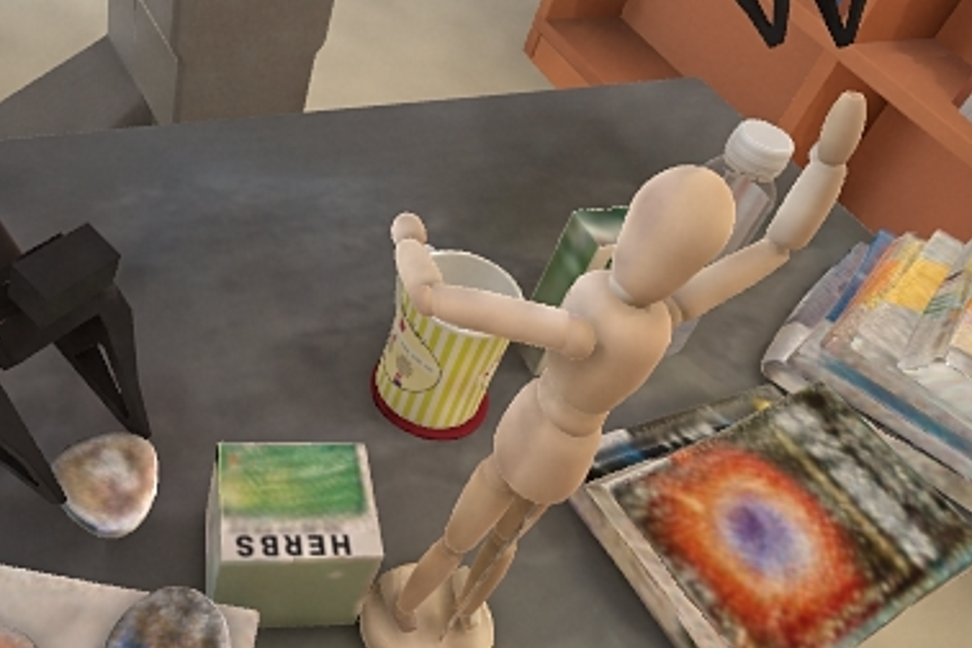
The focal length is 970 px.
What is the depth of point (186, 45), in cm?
102.6
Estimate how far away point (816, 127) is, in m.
1.996
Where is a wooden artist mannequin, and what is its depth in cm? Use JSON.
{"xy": [556, 435], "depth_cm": 39.8}
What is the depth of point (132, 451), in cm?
53.9
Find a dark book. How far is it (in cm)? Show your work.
Pixel: (826, 556)
Edges: (722, 429), (874, 632)
Size in the image = √((874 - 722)² + (632 - 429)²) = 254 px
Actual size ≈ 15.5 cm
Depth = focal length × actual size / size in the image = 970 × 15.5 / 254 = 59.2 cm
